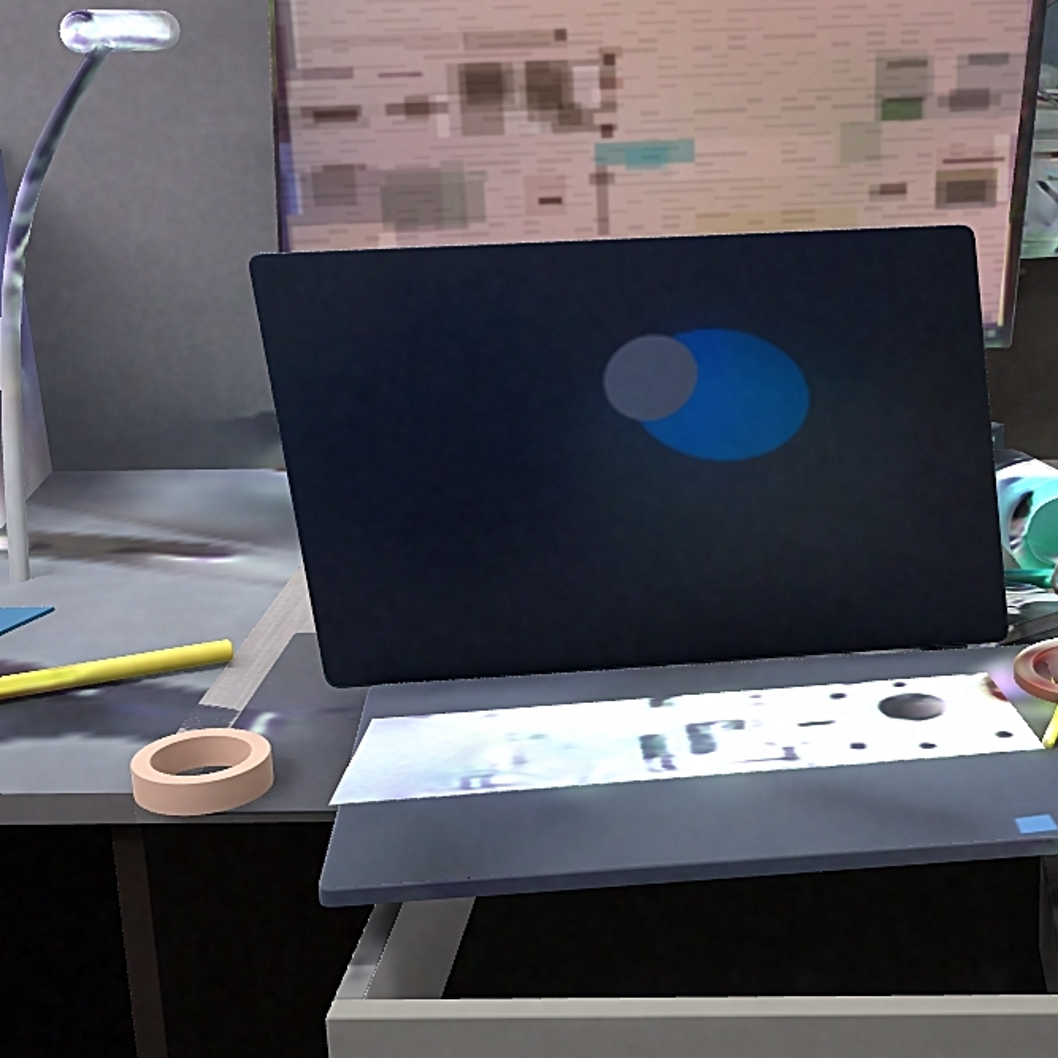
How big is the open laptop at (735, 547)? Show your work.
Real size ~ 40.2 cm
Endpoints: (306, 579), (1000, 528)
Size in pixels = sqrt((1000 - 306)**2 + (579 - 528)**2) = 696 px
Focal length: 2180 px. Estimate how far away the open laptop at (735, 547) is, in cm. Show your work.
Depth = focal length * real size / size in pixels = 2180 * 40.2 / 696 = 125.9 cm
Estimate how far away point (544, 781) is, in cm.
110.5
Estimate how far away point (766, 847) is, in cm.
103.0
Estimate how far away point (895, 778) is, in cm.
110.2
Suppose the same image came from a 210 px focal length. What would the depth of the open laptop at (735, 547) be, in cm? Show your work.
Depth = focal length * real size / size in pixels = 210 * 40.2 / 696 = 12.1 cm
